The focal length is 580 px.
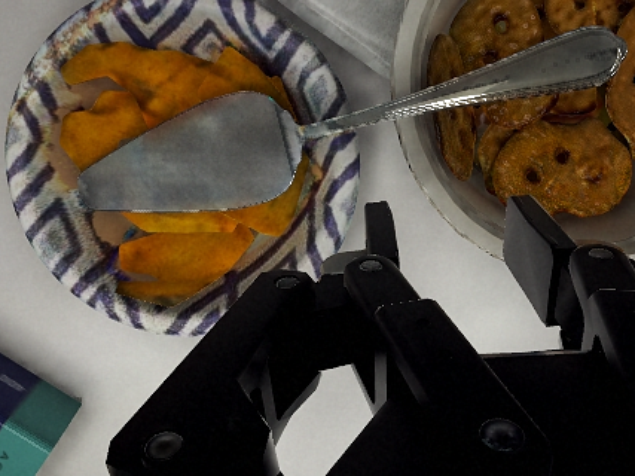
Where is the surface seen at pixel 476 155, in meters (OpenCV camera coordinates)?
(0.072, -0.038, 0.264)

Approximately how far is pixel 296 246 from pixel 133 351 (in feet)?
0.348

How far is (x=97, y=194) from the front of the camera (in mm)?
268

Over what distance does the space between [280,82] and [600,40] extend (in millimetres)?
128

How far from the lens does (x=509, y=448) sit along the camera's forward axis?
74mm

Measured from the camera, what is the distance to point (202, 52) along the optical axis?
26.4 centimetres

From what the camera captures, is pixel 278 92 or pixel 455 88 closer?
pixel 455 88

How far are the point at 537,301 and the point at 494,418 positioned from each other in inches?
3.07

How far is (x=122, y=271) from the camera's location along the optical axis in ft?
0.885

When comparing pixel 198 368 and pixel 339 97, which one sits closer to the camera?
pixel 198 368

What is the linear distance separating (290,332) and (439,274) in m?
0.182

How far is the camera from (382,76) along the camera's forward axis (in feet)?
0.892

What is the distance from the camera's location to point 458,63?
0.808 feet

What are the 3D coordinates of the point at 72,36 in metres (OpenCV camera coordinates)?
(-0.101, -0.083, 0.240)

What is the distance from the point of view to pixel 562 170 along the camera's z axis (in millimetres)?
251

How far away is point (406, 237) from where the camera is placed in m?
0.288

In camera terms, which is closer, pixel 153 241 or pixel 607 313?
pixel 607 313
